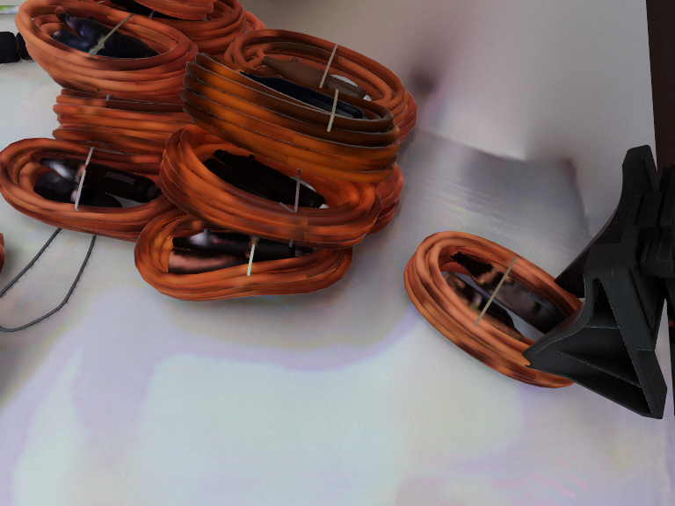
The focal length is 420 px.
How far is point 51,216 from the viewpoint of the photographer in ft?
1.018

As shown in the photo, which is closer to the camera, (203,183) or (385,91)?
(203,183)

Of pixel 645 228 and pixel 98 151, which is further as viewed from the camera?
pixel 98 151

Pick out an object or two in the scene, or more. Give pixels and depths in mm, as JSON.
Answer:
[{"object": "orange coil", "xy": [533, 300], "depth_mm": 297}]

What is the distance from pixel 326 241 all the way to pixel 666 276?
0.176 m

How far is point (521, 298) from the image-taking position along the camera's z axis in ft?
0.981

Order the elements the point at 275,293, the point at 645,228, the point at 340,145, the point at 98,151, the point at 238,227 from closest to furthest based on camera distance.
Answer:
the point at 645,228 → the point at 340,145 → the point at 238,227 → the point at 275,293 → the point at 98,151

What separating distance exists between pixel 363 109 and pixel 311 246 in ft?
0.349

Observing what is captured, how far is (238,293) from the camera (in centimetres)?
29.6

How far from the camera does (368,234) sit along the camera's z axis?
35.6 centimetres

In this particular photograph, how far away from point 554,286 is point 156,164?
318 millimetres

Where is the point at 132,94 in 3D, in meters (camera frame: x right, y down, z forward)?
(-0.160, -0.124, 0.327)

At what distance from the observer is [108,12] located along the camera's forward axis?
358mm

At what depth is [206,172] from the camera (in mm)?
265

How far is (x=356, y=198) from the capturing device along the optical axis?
0.917 ft

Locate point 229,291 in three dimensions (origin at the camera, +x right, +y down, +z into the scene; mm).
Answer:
(-75, 27, 292)

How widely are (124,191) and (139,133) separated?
0.044 m

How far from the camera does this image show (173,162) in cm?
26.9
